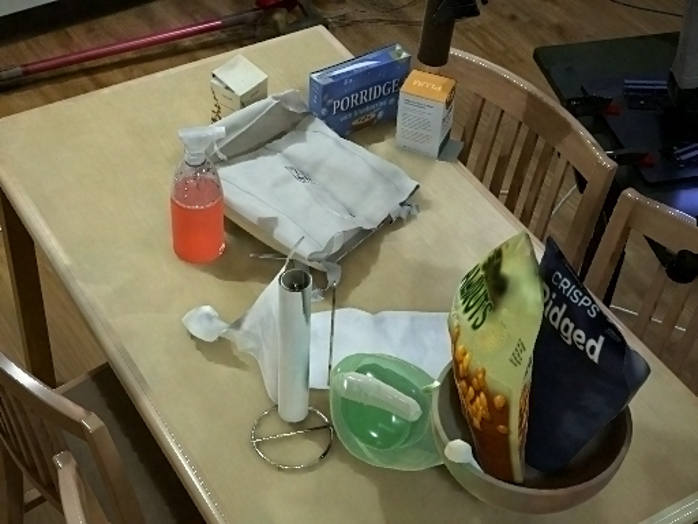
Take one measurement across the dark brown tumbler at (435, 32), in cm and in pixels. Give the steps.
Real span ≈ 5.4 cm
Endpoints: (421, 30), (452, 36)
Span in the image = √((452 - 421)² + (36 - 30)²) = 32 px
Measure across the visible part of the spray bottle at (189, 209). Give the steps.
Real span ≈ 8.5 cm
Endpoints: (170, 210), (223, 209)
Span in the image = √((223 - 170)² + (210 - 209)²) = 53 px
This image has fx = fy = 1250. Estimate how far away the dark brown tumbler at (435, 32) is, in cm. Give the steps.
Depth = focal length · real span / span in the image = 1250 · 5.4 / 32 = 210.9 cm
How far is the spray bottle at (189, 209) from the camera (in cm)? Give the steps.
Depth = focal length · real span / span in the image = 1250 · 8.5 / 53 = 200.5 cm
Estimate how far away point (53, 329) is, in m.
2.969
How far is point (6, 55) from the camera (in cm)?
374.0
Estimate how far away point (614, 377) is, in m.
1.690
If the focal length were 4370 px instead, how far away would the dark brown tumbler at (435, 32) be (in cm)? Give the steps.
Depth = focal length · real span / span in the image = 4370 · 5.4 / 32 = 737.4 cm
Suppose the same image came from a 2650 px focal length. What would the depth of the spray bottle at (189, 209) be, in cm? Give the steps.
Depth = focal length · real span / span in the image = 2650 · 8.5 / 53 = 425.0 cm
